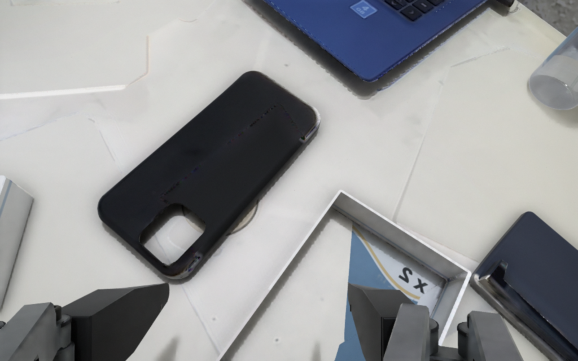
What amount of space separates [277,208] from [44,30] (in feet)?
0.807

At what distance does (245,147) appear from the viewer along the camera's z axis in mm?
239

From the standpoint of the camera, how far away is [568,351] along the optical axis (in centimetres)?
19.8

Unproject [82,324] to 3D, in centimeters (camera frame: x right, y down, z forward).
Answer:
(-5.2, 3.7, 8.8)

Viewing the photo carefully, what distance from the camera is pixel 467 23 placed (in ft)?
1.130

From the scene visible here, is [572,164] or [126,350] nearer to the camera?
[126,350]

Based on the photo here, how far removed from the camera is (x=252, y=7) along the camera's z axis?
0.324m

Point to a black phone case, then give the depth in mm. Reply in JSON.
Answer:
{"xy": [228, 171], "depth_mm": 229}

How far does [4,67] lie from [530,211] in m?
0.407

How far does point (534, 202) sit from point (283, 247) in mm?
190

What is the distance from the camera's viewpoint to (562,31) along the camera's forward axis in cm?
42.3

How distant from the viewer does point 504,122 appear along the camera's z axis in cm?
29.0

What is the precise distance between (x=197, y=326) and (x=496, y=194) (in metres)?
0.226

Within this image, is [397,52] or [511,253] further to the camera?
[397,52]

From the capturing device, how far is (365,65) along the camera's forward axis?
10.92 inches

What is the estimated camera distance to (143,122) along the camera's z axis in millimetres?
255

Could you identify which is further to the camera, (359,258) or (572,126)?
(572,126)

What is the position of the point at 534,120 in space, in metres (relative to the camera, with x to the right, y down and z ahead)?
(0.208, -0.050, 0.294)
